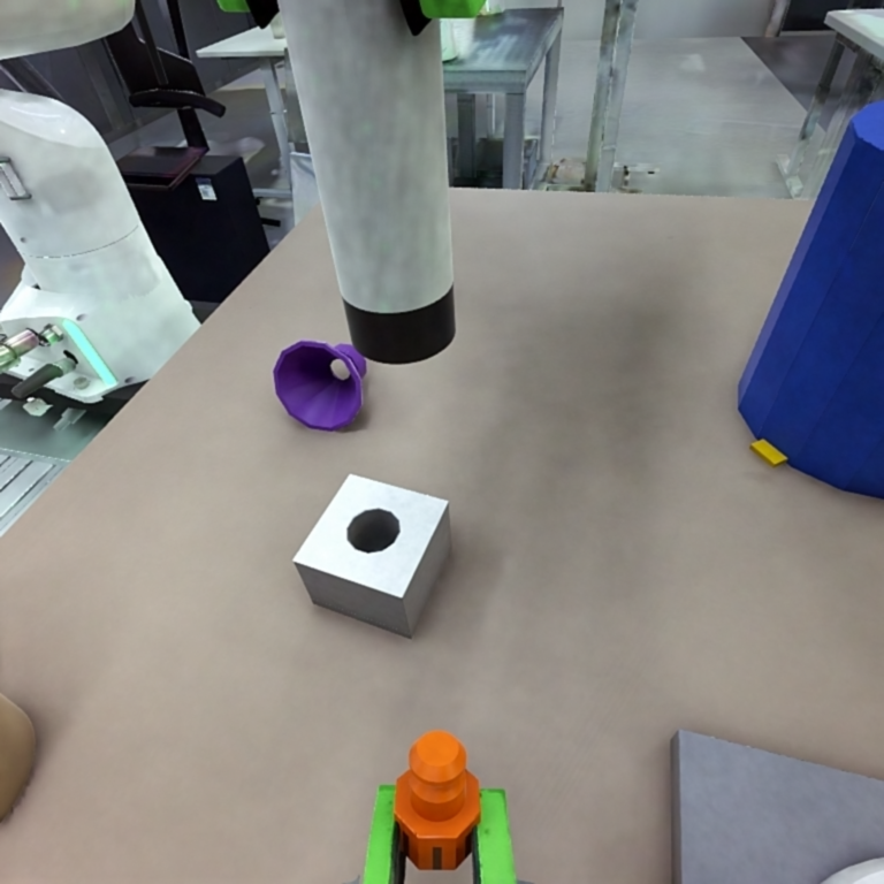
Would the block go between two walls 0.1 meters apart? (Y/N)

Y

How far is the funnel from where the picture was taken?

Somewhere near 0.372 meters.

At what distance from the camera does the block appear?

0.230 meters, roughly.

